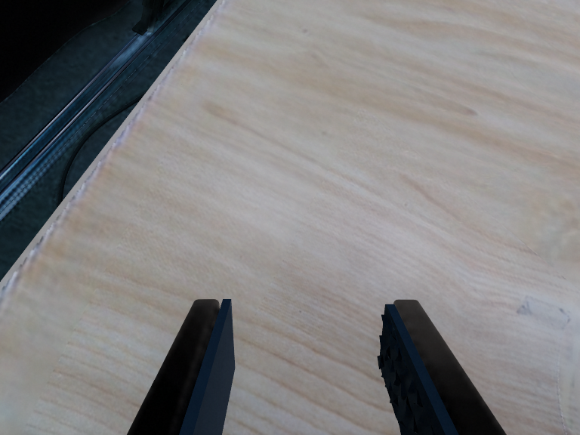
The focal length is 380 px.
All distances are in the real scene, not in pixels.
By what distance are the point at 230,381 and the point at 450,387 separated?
0.161 feet

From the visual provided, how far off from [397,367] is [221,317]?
0.127ft

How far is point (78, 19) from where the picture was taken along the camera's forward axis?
1076mm

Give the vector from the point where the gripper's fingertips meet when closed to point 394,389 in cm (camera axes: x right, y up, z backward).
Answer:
(1.9, -0.8, 1.1)

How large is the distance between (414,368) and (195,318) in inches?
1.81

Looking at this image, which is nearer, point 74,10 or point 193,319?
point 193,319

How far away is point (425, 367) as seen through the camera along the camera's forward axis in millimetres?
68

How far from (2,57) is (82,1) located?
10.56 inches

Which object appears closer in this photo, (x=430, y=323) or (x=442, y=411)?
(x=442, y=411)

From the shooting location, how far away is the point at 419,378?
2.59 inches

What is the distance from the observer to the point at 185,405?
0.061 meters

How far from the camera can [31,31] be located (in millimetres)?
984

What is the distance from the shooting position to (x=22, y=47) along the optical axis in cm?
98.5

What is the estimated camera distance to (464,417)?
0.188 ft

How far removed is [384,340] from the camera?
89 mm

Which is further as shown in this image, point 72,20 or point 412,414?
point 72,20

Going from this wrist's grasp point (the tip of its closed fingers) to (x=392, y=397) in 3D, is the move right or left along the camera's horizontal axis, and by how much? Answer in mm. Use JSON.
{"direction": "right", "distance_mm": 18}

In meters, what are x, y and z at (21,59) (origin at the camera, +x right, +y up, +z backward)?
(-0.711, 0.419, -0.995)

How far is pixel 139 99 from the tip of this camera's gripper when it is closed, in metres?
1.053

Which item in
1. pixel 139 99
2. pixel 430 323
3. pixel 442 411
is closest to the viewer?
pixel 442 411

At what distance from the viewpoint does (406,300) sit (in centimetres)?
8.9

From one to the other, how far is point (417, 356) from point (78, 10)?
4.336 feet

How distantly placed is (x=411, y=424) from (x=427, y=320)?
22 millimetres

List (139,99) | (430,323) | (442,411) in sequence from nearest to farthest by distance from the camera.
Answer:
(442,411) → (430,323) → (139,99)

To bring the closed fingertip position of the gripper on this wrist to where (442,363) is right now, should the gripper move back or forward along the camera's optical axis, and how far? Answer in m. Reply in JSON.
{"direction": "back", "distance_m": 0.024}

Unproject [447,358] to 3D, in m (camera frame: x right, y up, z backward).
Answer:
(0.029, -0.026, -0.070)

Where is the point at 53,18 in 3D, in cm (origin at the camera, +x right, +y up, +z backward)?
(-64.2, 53.9, -101.8)
